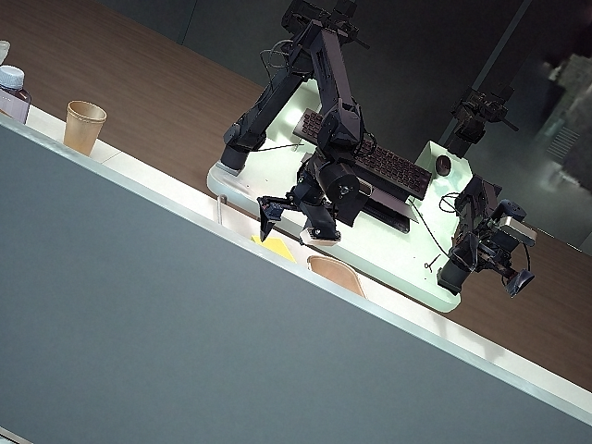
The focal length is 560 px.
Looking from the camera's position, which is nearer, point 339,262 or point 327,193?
point 327,193

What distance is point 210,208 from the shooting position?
46.68 inches

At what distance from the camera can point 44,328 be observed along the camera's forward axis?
1.695 feet

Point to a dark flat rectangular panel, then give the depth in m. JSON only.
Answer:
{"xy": [378, 202], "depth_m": 1.480}

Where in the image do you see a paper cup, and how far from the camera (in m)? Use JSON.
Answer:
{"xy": [82, 122], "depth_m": 1.072}

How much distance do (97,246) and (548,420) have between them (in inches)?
15.56

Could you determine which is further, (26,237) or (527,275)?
(527,275)

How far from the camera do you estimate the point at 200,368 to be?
0.500 m

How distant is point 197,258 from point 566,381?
107.2 cm

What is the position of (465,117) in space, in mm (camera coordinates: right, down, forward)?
(580, -356, 1917)

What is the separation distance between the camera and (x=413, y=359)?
0.454m

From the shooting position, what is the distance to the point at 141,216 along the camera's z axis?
0.451 m

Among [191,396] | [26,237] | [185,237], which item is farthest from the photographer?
[191,396]

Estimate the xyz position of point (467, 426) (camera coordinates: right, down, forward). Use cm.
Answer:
(14.4, 17.1, 46.9)

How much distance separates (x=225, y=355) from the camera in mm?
489

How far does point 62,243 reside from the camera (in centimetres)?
47.6

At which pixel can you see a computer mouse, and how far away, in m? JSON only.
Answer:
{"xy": [444, 163], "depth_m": 1.741}

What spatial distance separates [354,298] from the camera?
452 millimetres

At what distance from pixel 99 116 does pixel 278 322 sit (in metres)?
0.820

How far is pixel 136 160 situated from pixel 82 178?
0.799 m
